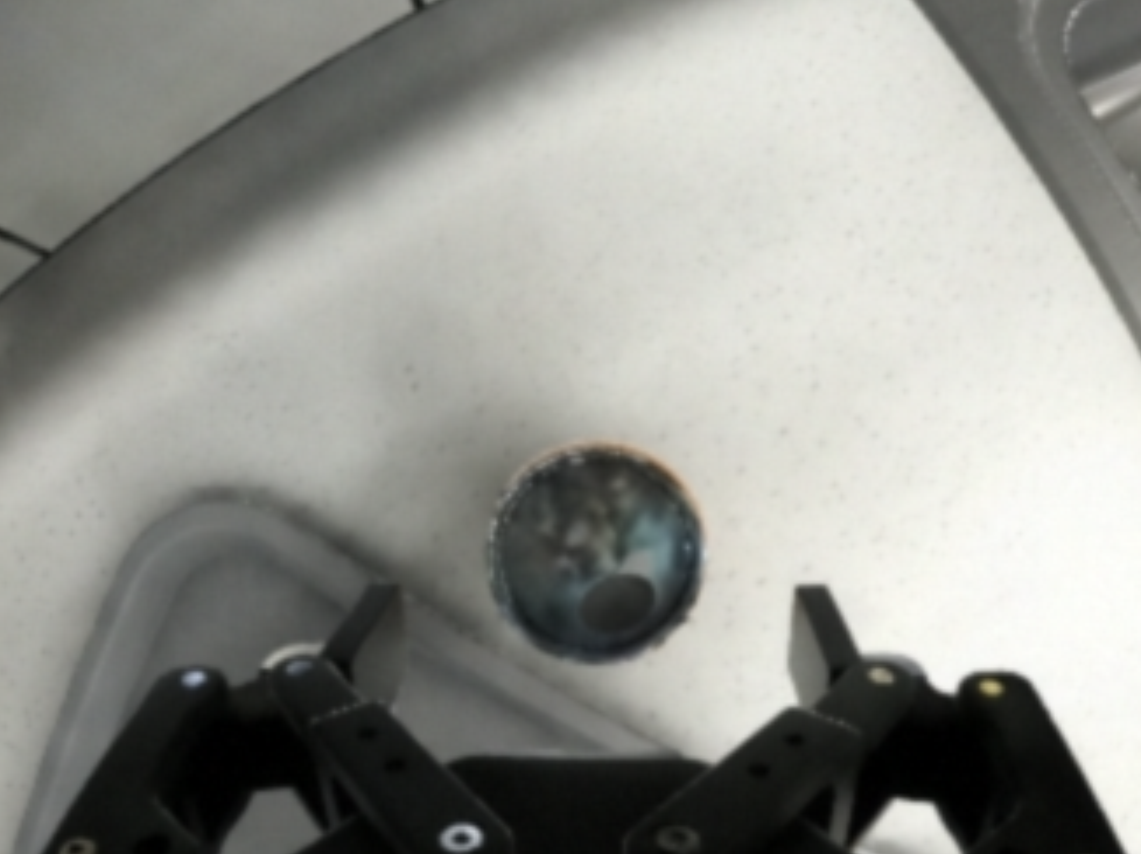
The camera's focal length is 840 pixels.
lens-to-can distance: 0.206 m
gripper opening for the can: 0.055 m
